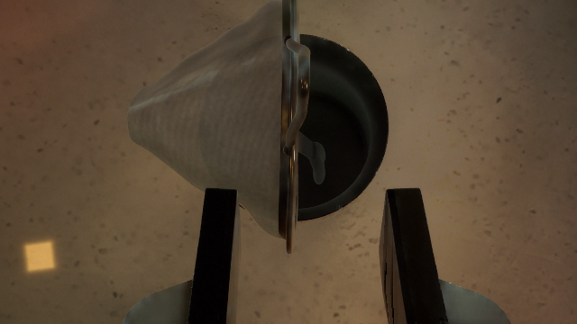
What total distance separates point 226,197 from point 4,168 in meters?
0.36

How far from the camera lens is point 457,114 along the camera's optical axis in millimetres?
443

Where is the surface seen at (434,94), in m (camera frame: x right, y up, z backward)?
(0.094, 0.044, -0.444)

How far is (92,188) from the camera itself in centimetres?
45.1

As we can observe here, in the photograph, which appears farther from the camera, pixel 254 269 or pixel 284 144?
pixel 254 269

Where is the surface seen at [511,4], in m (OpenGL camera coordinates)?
(0.145, 0.103, -0.446)

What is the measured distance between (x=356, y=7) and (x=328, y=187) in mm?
120

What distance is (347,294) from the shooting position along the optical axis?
0.44 metres

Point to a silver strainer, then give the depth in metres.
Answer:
(260, 98), 0.215 metres

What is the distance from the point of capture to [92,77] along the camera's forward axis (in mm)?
457

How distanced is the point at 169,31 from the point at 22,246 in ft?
0.56

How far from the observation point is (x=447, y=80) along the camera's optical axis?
1.459 ft

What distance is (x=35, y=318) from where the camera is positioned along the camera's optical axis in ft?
1.47

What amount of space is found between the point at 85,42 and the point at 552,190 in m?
0.32

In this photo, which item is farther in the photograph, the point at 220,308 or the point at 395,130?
the point at 395,130

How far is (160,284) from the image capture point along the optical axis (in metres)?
0.45

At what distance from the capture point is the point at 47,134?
17.93 inches

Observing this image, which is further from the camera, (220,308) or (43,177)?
(43,177)
